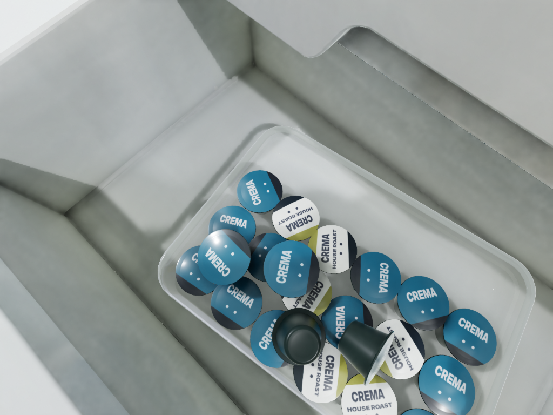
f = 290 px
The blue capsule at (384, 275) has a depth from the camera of 21.9 cm.
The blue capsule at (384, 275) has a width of 3.9 cm.
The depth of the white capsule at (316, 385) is 20.1 cm.
